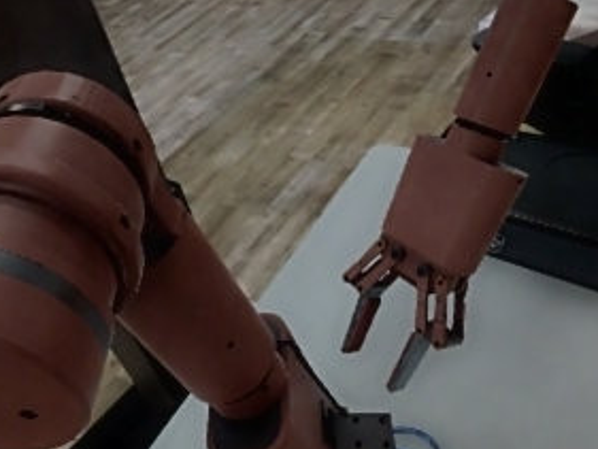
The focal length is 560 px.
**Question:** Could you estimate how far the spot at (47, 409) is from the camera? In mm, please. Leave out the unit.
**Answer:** 120

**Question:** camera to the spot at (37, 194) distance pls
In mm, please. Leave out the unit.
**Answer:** 135

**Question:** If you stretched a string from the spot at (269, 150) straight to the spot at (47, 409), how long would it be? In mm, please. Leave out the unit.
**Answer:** 2265

